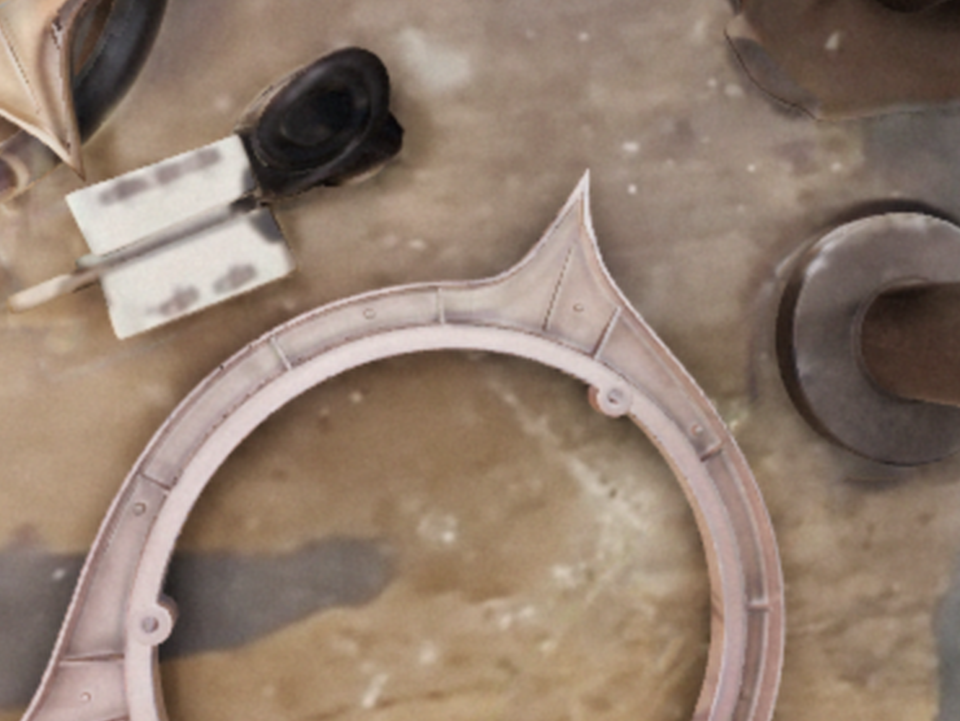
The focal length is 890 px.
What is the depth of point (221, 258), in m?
0.280
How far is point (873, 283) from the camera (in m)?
0.332
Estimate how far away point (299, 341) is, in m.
0.301
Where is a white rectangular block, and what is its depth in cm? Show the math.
Location: (208, 239)
Edges: (5, 302), (259, 204)
Size in pixels = √((259 − 5)² + (302 − 204)²) = 272 px
True size ≈ 8.2 cm
Depth = focal length × true size ÷ size in pixels = 890 × 8.2 ÷ 272 = 26.8 cm
